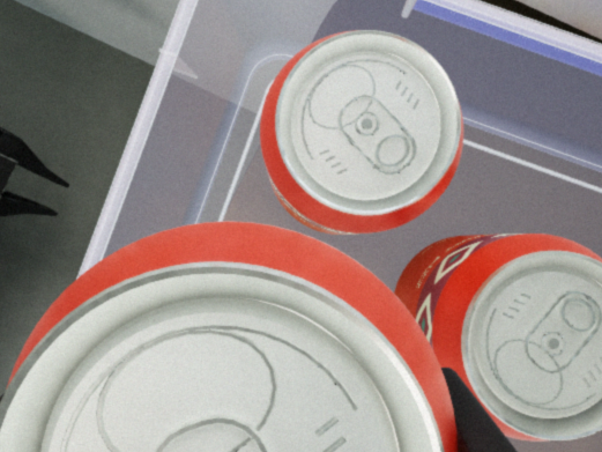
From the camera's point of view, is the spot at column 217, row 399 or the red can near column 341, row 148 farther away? red can near column 341, row 148
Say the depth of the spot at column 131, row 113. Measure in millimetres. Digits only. 1085
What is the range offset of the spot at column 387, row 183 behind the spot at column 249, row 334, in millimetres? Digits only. 134
